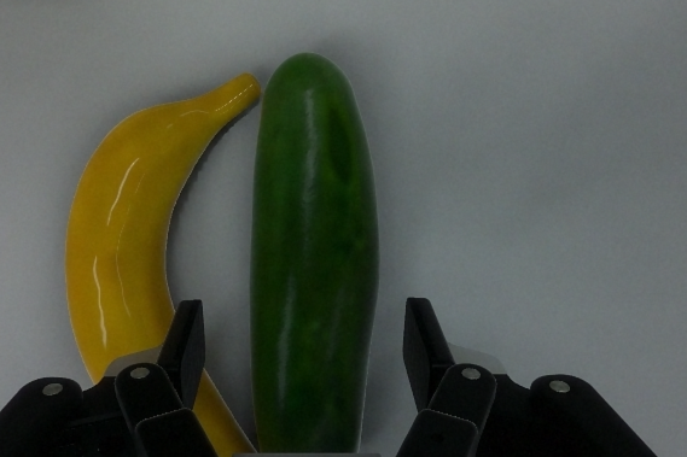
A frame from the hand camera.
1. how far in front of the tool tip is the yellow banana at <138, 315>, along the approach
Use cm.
2.3 cm
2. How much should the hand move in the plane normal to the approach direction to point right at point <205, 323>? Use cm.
left by 4.0 cm, down by 3.1 cm
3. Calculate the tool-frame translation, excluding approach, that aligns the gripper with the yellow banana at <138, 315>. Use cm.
left by 5.9 cm, down by 1.2 cm
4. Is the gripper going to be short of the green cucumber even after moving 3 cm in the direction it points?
no
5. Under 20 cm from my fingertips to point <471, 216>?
yes
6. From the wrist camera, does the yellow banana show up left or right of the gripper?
left
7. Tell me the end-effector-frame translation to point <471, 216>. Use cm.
right by 6.6 cm, up by 1.3 cm, forward by 5.8 cm
